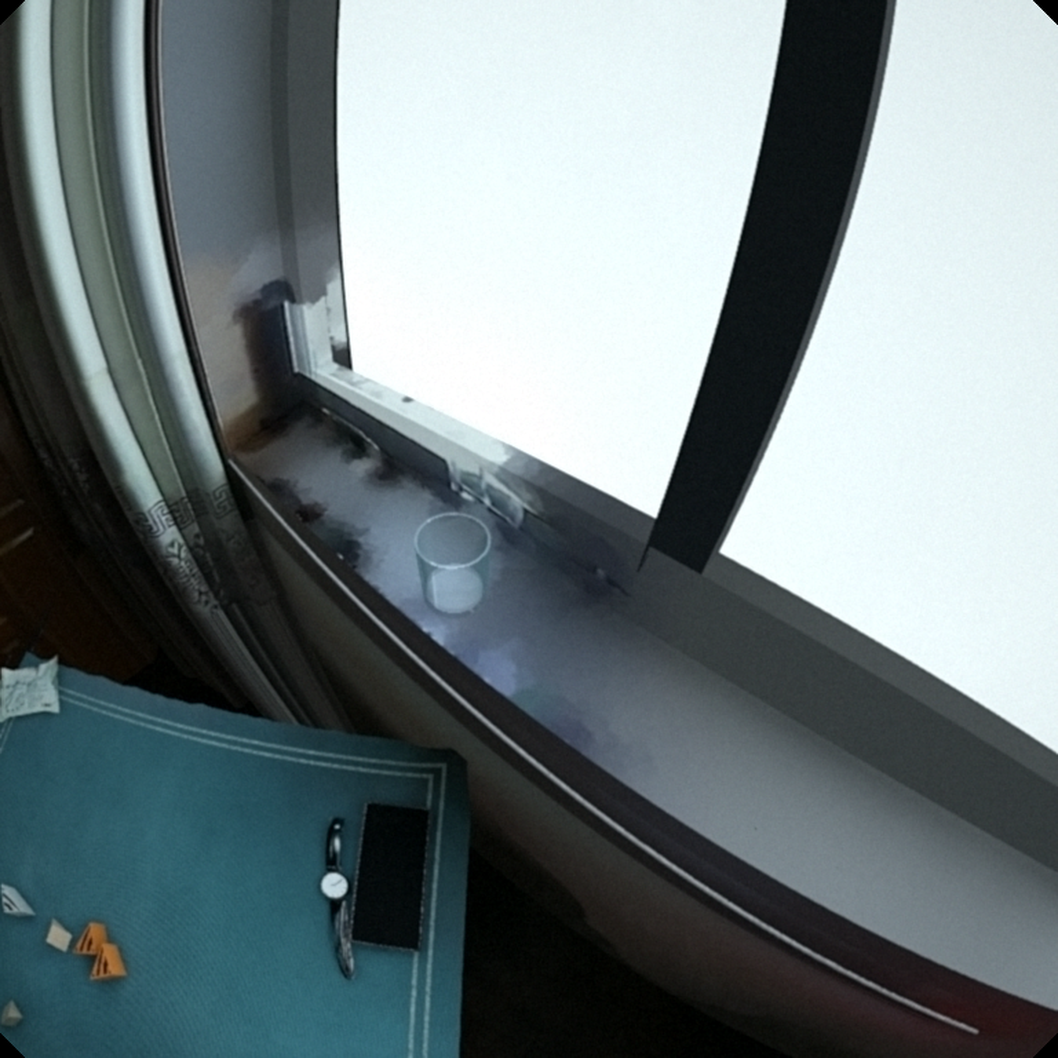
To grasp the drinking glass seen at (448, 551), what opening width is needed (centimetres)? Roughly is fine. About 5 centimetres.
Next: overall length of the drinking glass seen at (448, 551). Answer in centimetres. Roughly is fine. About 9 centimetres.
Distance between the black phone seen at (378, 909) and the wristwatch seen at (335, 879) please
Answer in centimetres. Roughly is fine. About 6 centimetres.
